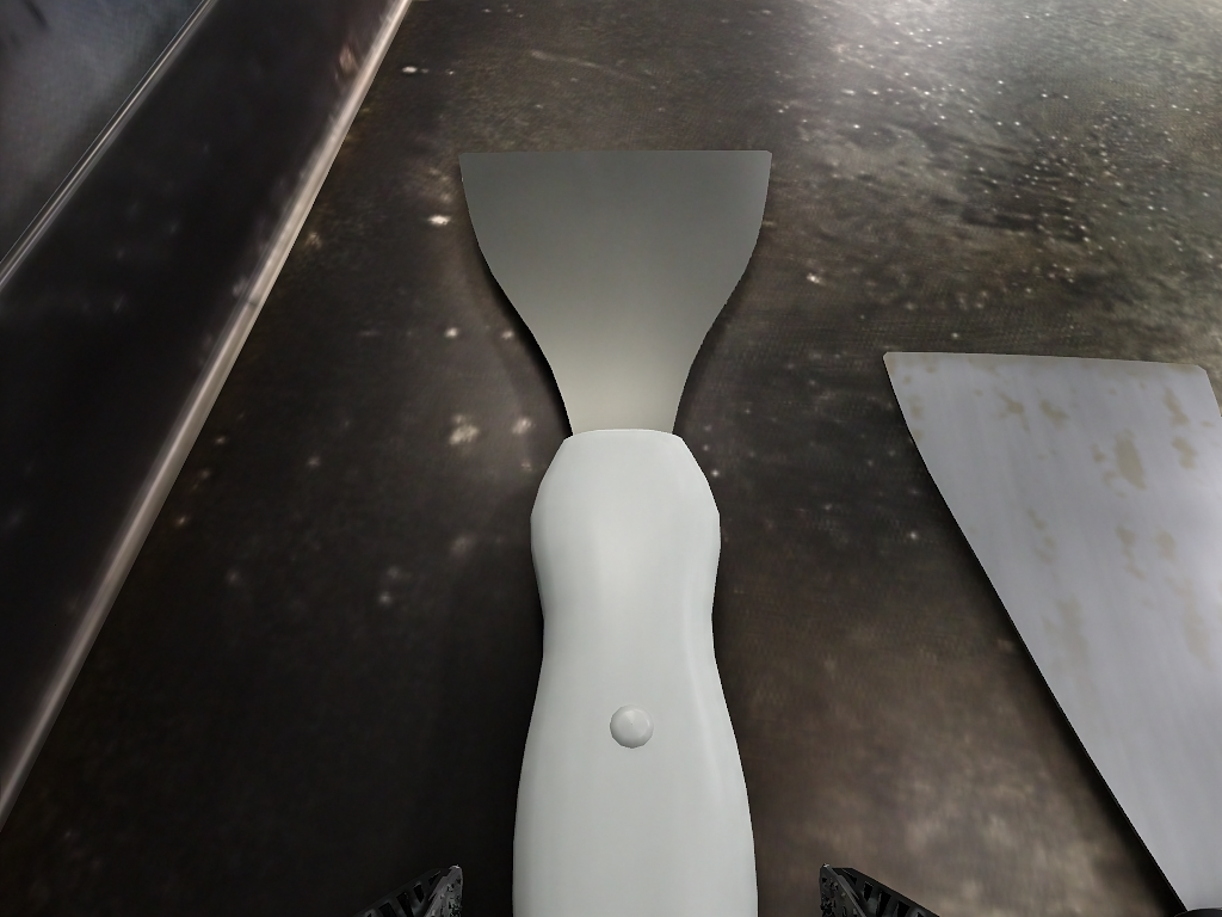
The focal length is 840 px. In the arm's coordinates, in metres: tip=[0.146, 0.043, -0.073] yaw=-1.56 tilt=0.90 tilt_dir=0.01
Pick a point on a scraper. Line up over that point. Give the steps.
Scraper: at (645, 590)
Where the gripper would land: (637, 863)
Error right in the picture ≈ 0.002 m
Error up in the picture ≈ 0.046 m
Picture right, in the arm's axes = (cos(yaw), sin(yaw)) = (cos(-1.56), sin(-1.56)) = (0.011, -1.000)
Picture up, in the arm's axes = (-sin(yaw), cos(yaw)) = (1.000, 0.011)
Move = error right * picture right + error up * picture up = 0.002 * (0.011, -1.000) + 0.046 * (1.000, 0.011) = (0.046, -0.001) m
Goal = tip + move = (0.146, 0.043) + (0.046, -0.001) = (0.192, 0.042) m
Length of the move = sqrt(0.046^2 + (-0.001)^2) = 0.046 m
Already lined up (within 0.02 m)? 0.046 >= 0.02, so no
